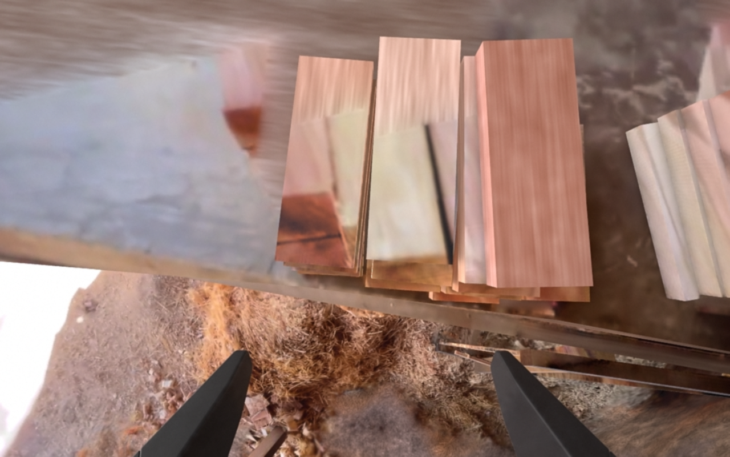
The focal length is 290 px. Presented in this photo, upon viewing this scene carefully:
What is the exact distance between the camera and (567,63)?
0.756ft

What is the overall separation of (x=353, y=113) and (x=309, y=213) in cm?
10.3

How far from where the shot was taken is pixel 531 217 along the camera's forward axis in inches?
8.70

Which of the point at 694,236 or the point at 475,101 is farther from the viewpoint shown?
the point at 694,236

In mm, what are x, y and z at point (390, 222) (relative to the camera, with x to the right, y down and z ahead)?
(21, -5, 242)

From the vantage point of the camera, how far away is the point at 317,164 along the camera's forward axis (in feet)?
0.880

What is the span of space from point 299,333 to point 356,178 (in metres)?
0.650

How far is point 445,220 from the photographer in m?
0.242

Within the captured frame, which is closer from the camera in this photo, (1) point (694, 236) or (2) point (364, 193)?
(2) point (364, 193)

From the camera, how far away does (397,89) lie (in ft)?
0.826

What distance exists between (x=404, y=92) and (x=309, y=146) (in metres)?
0.098

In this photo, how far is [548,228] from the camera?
8.67 inches

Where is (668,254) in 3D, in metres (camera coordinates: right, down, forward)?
(0.336, 0.029, 0.318)

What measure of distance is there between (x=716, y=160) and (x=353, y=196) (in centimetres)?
35.7

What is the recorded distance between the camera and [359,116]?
0.890ft

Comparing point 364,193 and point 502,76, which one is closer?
point 502,76

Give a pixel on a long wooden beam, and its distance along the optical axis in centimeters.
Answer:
(576,360), 32.4 centimeters

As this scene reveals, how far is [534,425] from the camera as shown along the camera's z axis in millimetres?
79

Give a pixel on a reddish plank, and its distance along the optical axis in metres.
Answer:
(534,161), 0.225 metres
